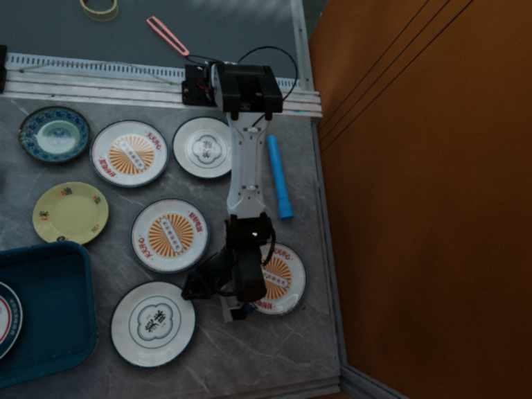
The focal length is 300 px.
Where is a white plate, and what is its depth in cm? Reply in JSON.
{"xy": [162, 321], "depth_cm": 65.4}
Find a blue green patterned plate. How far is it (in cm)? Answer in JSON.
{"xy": [71, 132], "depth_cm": 71.4}
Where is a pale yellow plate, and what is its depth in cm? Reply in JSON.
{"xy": [89, 206], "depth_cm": 68.1}
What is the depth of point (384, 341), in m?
0.62
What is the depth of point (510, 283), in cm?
37.4
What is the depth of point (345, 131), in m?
0.78
